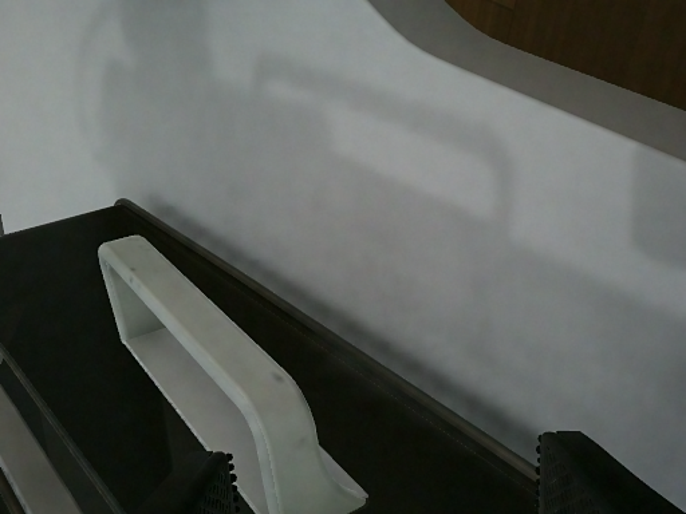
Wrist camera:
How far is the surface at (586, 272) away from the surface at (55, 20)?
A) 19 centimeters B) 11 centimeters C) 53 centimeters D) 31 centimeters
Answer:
D) 31 centimeters
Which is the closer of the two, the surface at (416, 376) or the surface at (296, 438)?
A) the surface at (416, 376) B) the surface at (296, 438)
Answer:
B) the surface at (296, 438)
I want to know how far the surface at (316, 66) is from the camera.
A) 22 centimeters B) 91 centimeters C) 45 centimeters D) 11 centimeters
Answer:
A) 22 centimeters
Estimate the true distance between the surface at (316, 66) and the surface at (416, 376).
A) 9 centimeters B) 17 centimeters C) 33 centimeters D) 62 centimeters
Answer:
A) 9 centimeters
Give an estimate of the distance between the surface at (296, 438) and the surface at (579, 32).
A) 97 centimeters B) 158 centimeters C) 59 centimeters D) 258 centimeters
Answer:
A) 97 centimeters
